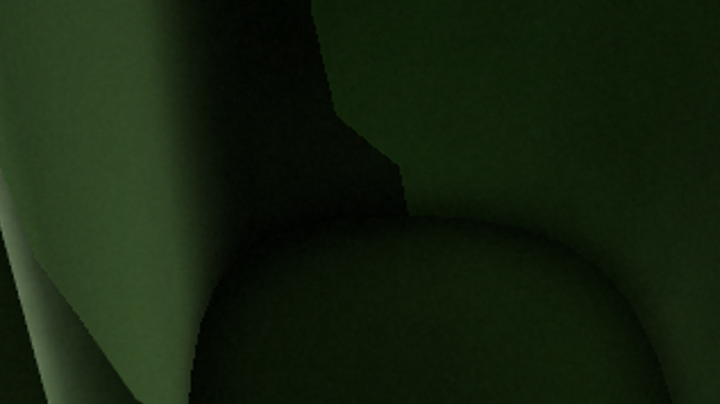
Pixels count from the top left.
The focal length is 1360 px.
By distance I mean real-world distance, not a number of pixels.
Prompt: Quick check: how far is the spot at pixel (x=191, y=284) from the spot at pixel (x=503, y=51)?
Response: It comes to 1.7 cm.

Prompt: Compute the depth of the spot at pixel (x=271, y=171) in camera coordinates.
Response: It's roughly 6.5 cm from the lens.

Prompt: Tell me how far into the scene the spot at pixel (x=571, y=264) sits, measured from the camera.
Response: The camera is 6.6 cm from the spot at pixel (x=571, y=264).

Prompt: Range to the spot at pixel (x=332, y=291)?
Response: Roughly 6.5 cm.

